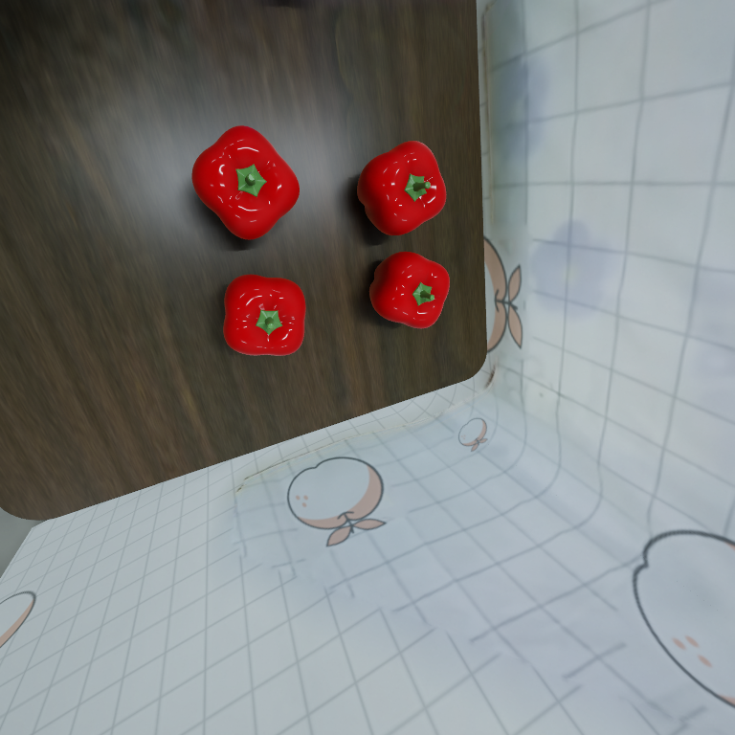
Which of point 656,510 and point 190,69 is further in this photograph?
point 656,510

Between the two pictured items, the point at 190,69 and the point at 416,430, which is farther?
the point at 416,430

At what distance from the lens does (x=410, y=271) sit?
36.7cm

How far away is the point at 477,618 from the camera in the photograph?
454 mm

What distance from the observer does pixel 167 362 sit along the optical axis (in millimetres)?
393

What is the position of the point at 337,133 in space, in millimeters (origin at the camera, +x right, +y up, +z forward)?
(-31, 243, 386)

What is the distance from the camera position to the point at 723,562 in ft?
1.325

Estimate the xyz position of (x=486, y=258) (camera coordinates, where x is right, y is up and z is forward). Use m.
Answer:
(0.193, 0.176, 0.604)

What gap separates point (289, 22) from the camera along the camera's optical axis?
1.125 ft

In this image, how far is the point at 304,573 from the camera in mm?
584

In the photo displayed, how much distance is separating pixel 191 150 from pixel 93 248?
12.7 centimetres

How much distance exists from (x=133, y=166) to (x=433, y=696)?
0.608 metres

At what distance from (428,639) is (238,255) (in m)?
0.496

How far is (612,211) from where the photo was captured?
400 mm

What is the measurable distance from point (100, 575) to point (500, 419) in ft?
2.727

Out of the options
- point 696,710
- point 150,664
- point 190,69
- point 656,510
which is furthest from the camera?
point 150,664

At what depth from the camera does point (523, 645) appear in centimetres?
41.8

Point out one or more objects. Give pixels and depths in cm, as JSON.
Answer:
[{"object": "red pepper", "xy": [389, 177], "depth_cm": 33.1}]
